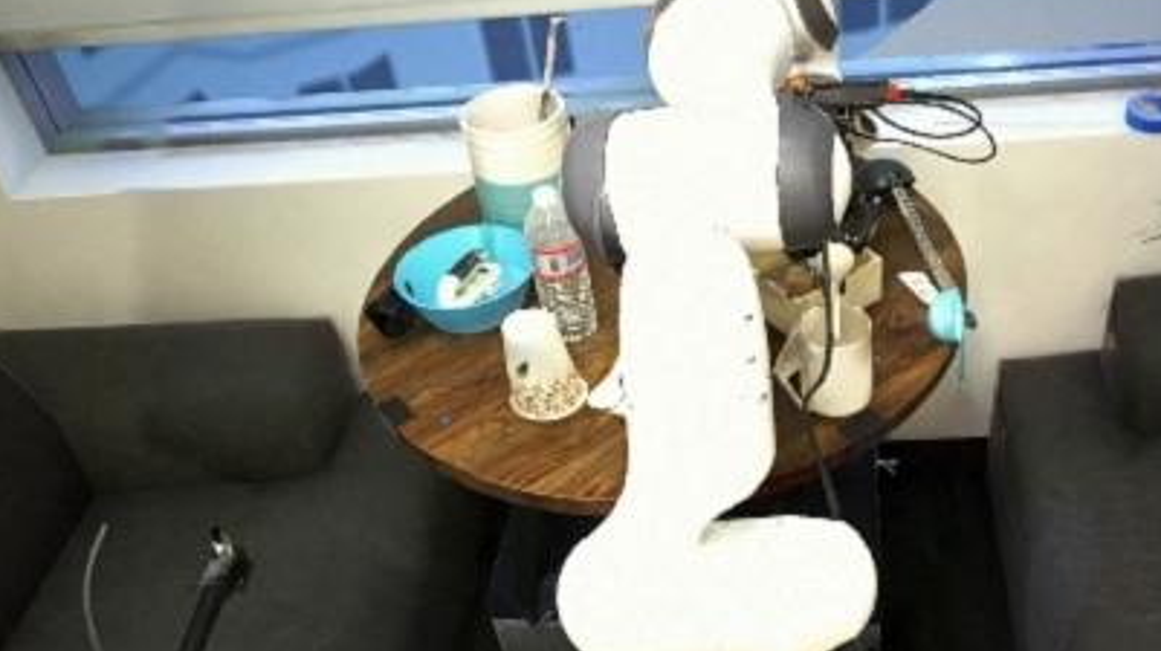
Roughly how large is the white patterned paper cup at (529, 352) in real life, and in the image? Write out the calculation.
Physical size ≈ 13.0 cm
Edge pixels: (511, 315), (561, 419)
Size in pixels = sqrt((561 - 511)^2 + (419 - 315)^2) = 115 px
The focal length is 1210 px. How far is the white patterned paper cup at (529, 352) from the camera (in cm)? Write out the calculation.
Distance = focal length * physical size / size in pixels = 1210 * 13.0 / 115 = 136.8 cm
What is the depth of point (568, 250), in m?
1.374
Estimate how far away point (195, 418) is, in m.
2.176
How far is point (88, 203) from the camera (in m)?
2.232
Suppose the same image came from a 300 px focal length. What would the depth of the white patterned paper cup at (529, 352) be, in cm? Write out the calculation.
Distance = focal length * physical size / size in pixels = 300 * 13.0 / 115 = 33.9 cm
